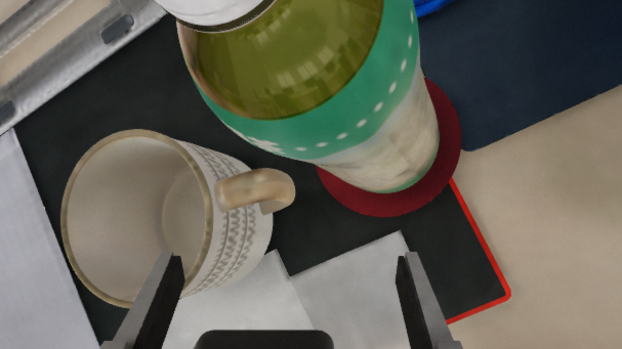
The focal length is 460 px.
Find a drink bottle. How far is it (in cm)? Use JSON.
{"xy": [343, 12], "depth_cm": 9.1}
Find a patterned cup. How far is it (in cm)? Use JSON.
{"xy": [213, 214], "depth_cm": 21.2}
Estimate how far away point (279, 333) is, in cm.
7.9
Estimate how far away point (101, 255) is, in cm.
25.1
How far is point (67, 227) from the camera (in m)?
0.235
